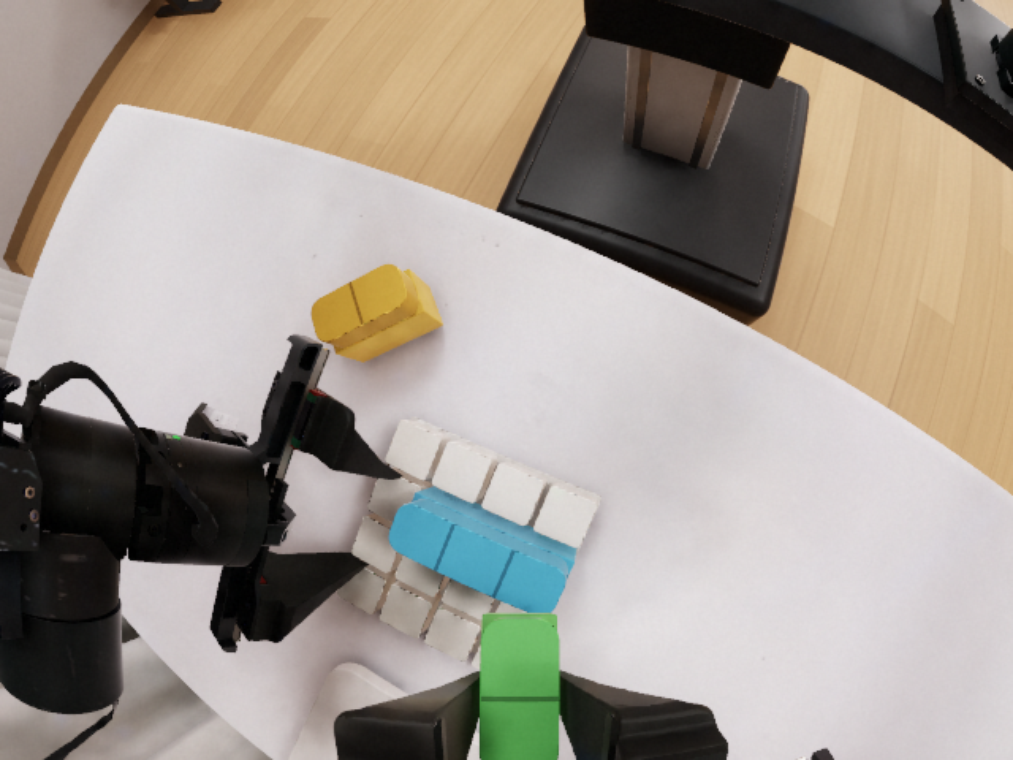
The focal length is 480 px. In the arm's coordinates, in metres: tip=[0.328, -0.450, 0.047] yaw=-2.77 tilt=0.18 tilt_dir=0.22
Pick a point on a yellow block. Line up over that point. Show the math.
Yellow block: pixel (379, 320)
Going straight down, the gripper lands at: (539, 612)
Offset right in the image ~ -0.086 m
Offset up in the image ~ 0.165 m
Image right, in the arm's axes = (cos(yaw), sin(yaw)) = (cos(-2.77), sin(-2.77)) = (-0.932, -0.363)
Image up, in the arm's axes = (-sin(yaw), cos(yaw)) = (0.363, -0.932)
Move = offset right * image right + offset up * image up = -0.086 * (-0.932, -0.363) + 0.165 * (0.363, -0.932) = (0.140, -0.123) m
Goal = tip + move = (0.328, -0.450) + (0.140, -0.123) = (0.468, -0.573) m
Length of the move = sqrt(0.140**2 + (-0.123)**2) = 0.186 m
Lined up before the move (within 0.02 m)? 0.186 >= 0.02, so no
